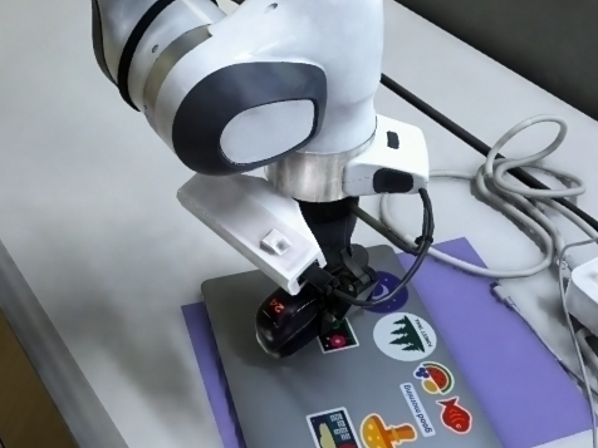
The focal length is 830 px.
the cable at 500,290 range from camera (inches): 34
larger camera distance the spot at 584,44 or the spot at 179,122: spot at 584,44
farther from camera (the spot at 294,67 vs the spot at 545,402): spot at 545,402
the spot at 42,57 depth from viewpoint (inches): 48
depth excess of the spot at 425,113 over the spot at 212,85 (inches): 25
